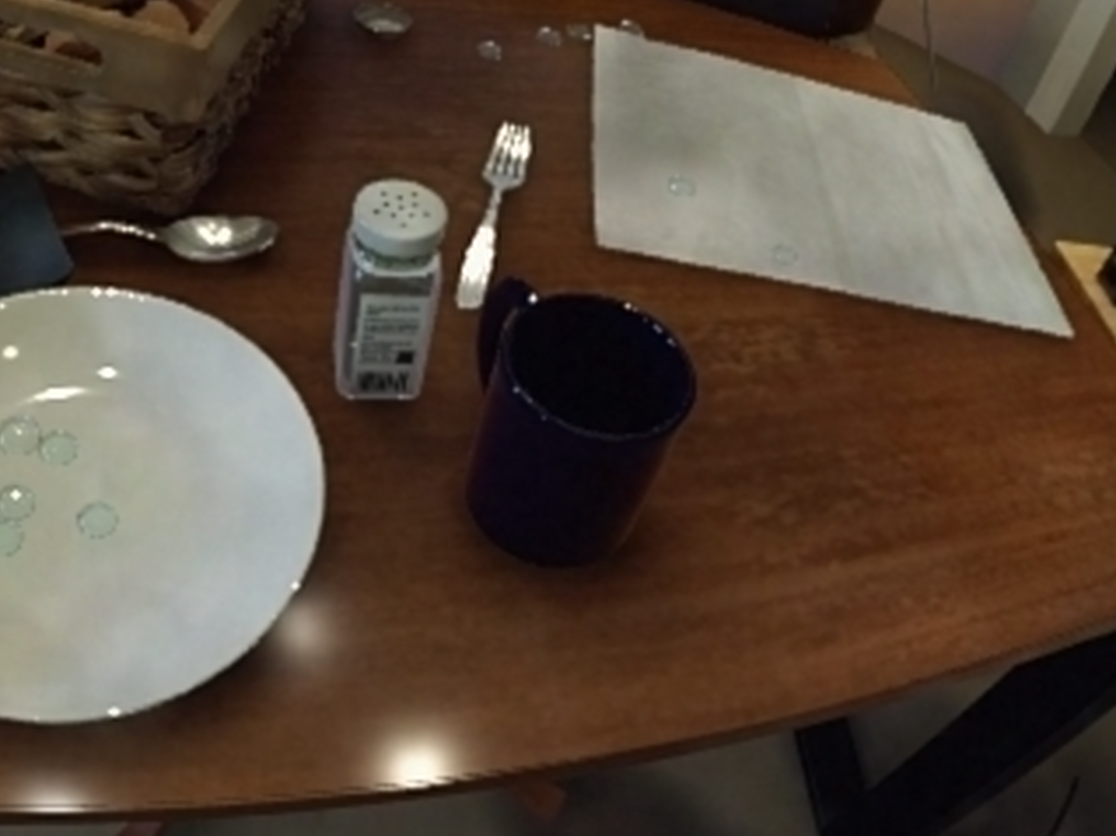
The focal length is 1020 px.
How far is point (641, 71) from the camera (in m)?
0.790
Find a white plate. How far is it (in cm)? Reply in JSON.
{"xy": [229, 494], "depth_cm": 41.4}
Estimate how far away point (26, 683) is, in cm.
31.9
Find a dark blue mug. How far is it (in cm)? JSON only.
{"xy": [610, 424], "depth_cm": 47.4}
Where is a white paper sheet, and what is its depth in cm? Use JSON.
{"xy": [921, 183], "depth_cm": 76.5}
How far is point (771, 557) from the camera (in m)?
0.470
